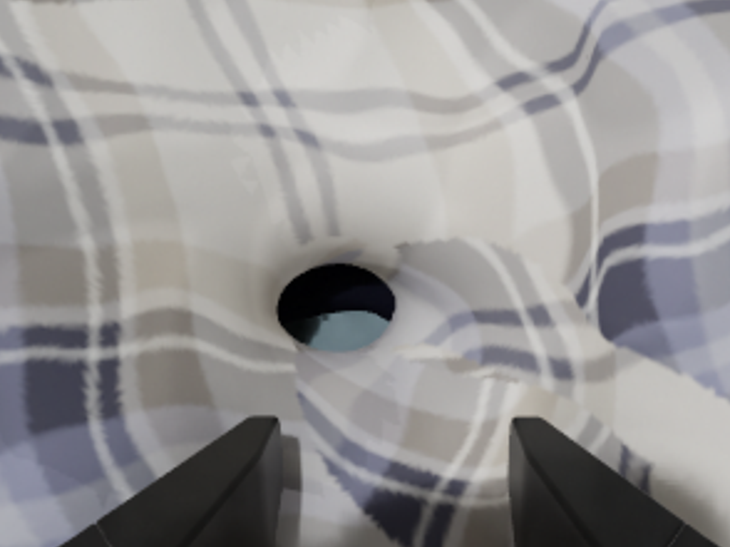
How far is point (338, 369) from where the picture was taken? about 13.9 cm
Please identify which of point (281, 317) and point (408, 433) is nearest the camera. point (408, 433)
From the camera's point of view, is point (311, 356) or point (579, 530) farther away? point (311, 356)
